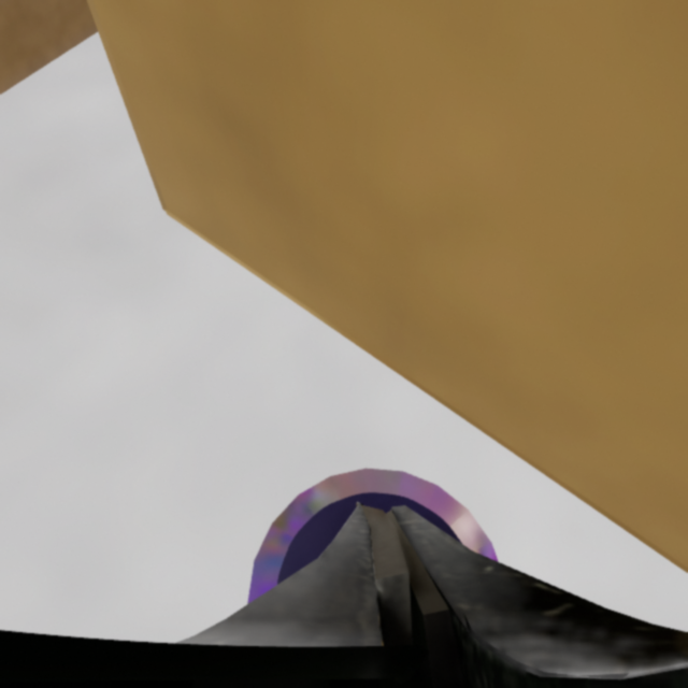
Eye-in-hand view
If you measured straight from the surface at column 53, row 664 to the surface at column 260, row 6 with a ruler, what would you get?
A: 0.124 meters
B: 0.232 meters
C: 0.067 meters
D: 0.036 meters
A
From the viewpoint of this shot, is the surface at column 260, row 6 under 0.2 meters away?
A: Yes
B: No
A
Hey, which is nearer the camera, the surface at column 507, row 144 or the surface at column 412, row 483?
A: the surface at column 412, row 483
B: the surface at column 507, row 144
B
I'm checking: the surface at column 249, row 15 further than 0.06 meters from the camera?
A: Yes
B: No
A
I'd like to know the distance between the surface at column 285, row 534 and the surface at column 507, row 144.
A: 0.082 meters
B: 0.342 meters
C: 0.167 meters
A
Tell me whether the surface at column 285, row 534 is closer to the camera than the surface at column 663, row 687.
A: No
B: Yes
A
